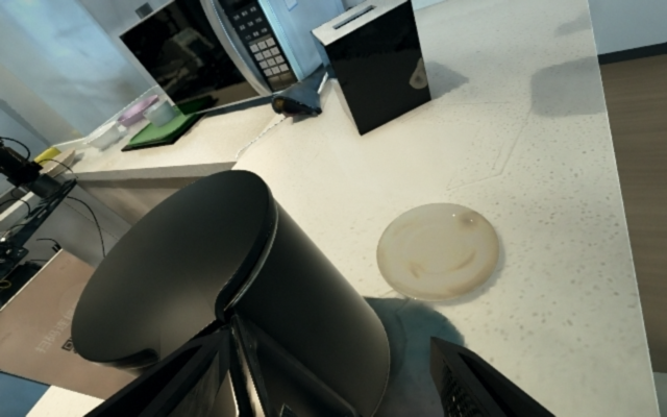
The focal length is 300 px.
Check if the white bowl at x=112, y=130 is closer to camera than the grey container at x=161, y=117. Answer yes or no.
no
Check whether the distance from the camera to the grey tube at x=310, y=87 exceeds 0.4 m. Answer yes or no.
yes
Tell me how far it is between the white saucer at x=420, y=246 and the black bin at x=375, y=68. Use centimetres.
approx. 28.2 cm
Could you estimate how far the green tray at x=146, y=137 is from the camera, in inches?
approx. 39.8 in
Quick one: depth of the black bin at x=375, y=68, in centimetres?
approx. 44.3 cm
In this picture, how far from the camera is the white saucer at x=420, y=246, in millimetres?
approx. 308 mm
